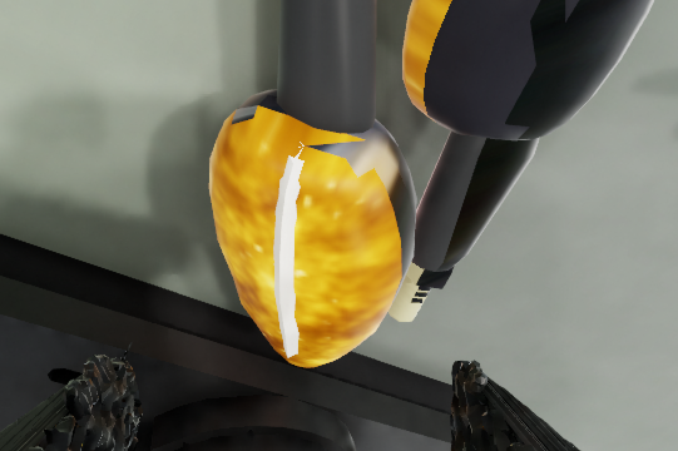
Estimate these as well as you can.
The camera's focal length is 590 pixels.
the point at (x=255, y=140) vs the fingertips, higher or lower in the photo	higher
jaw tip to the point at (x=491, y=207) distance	5.6 cm
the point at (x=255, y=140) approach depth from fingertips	3.2 cm
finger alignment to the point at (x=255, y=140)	0.8 cm left / 3.0 cm up
